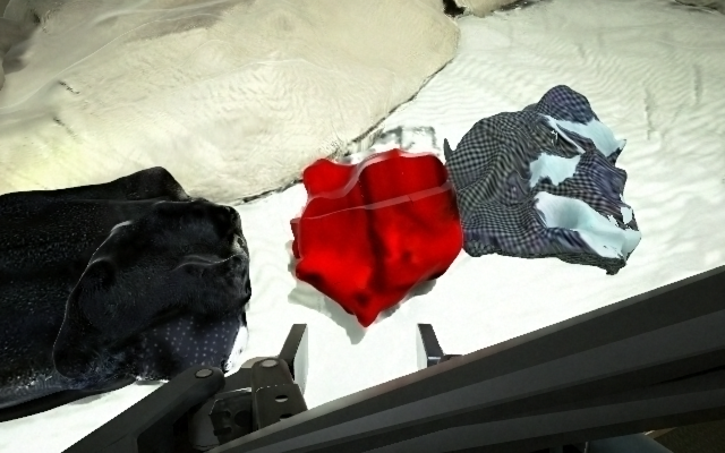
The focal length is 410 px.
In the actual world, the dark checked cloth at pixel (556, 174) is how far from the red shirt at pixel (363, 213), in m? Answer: 0.278 meters.
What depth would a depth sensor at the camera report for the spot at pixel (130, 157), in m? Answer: 0.524 meters.
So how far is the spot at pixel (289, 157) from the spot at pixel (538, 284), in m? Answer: 0.345 meters.
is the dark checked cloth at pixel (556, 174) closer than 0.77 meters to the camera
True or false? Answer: True.
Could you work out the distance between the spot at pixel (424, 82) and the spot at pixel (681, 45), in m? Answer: 0.688 meters.
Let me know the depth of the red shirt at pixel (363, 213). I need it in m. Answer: 0.396 meters.
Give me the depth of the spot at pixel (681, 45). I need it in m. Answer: 1.003 meters.
